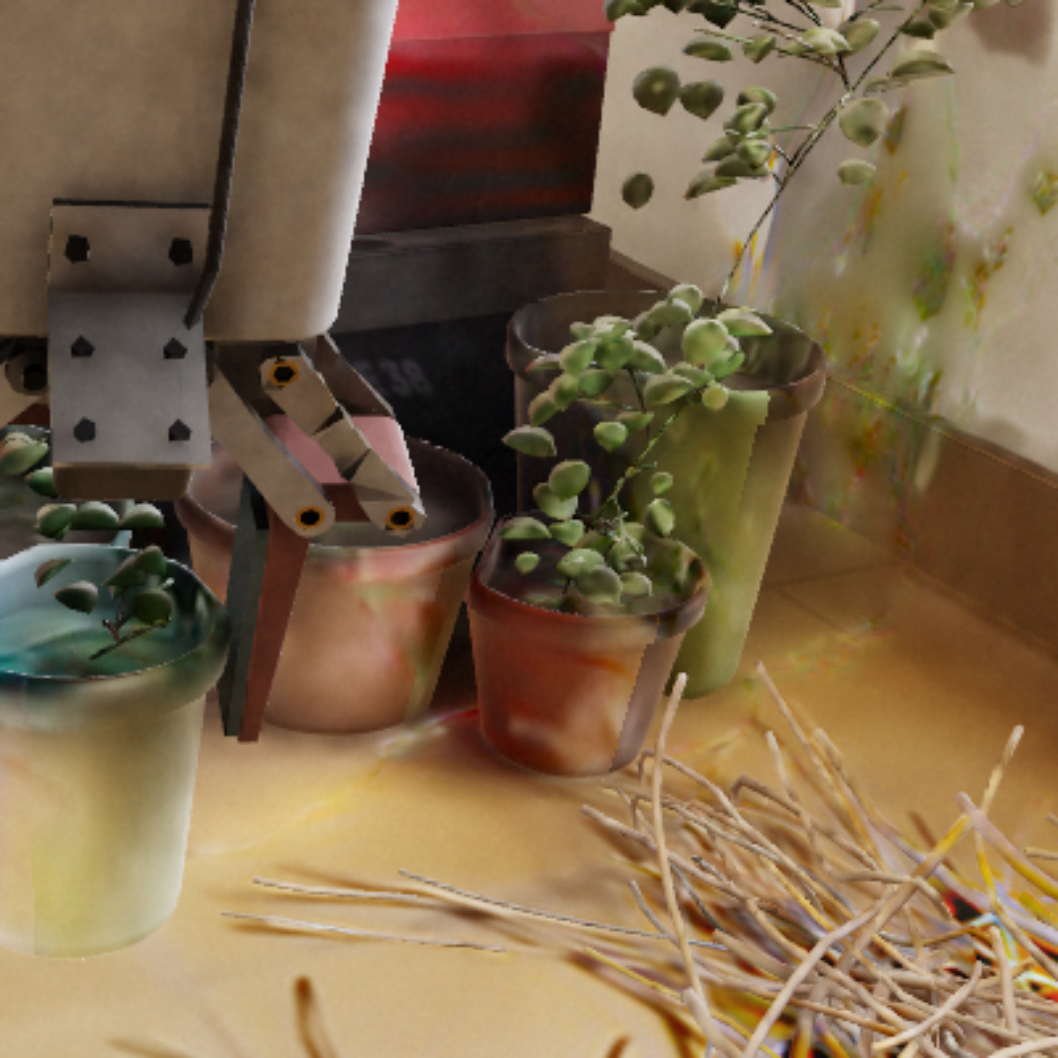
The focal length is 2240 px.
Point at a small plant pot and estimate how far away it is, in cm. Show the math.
Pixel: (101, 650)
Endpoints: (75, 544), (75, 960)
Span in the image = 960 - 544 = 416 px
Actual span ≈ 9.1 cm
Distance = focal length × actual span / span in the image = 2240 × 9.1 / 416 = 49.0 cm
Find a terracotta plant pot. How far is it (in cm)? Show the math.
Pixel: (592, 616)
Endpoints: (543, 772), (657, 303)
Span in the image = √((657 - 543)² + (772 - 303)²) = 483 px
Actual span ≈ 15.4 cm
Distance = focal length × actual span / span in the image = 2240 × 15.4 / 483 = 71.4 cm
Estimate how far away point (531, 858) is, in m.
0.68
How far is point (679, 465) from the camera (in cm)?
73.7
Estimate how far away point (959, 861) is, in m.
0.69
